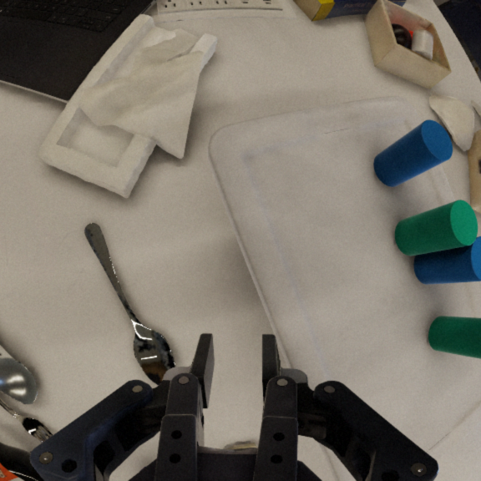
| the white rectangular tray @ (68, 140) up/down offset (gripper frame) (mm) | 131 up |
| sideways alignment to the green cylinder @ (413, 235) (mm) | 119 right |
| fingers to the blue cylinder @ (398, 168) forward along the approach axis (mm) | 62 |
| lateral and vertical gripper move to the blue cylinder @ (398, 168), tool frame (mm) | 109 right / 97 up |
